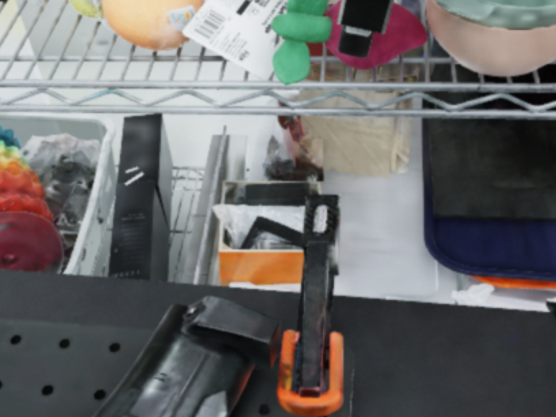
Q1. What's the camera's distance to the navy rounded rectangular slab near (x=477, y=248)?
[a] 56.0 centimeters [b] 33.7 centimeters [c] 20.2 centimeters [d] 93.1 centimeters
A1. [d]

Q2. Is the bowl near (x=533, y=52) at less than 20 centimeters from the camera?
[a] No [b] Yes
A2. [a]

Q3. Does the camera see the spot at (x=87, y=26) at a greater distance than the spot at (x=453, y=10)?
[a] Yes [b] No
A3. [a]

